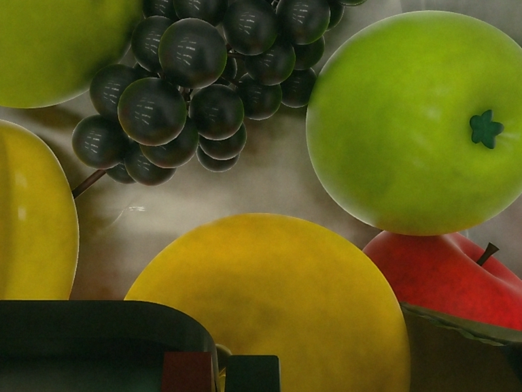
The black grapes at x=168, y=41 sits 3 inches from the gripper's fingertips.
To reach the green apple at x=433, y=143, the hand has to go right.
